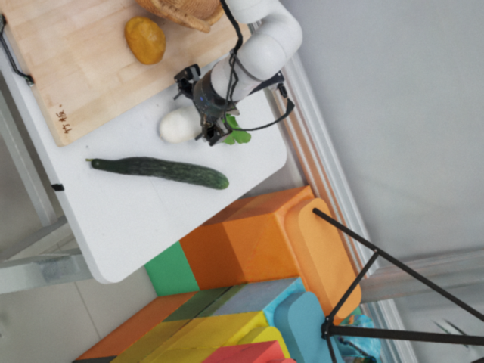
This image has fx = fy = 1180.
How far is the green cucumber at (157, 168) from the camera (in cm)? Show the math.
Physical size ≈ 3.3 cm
Edges: (156, 176), (159, 158)
Size in pixels = sqrt((159 - 156)^2 + (176 - 158)^2) = 18 px
Depth = focal length * physical size / size in pixels = 1180 * 3.3 / 18 = 216.3 cm
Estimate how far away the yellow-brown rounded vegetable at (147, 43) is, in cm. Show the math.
Physical size ≈ 9.3 cm
Edges: (134, 16), (157, 63)
Size in pixels = sqrt((157 - 134)^2 + (63 - 16)^2) = 52 px
Depth = focal length * physical size / size in pixels = 1180 * 9.3 / 52 = 211.0 cm
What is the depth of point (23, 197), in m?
2.617
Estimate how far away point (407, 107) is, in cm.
252.0
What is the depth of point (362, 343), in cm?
264.0
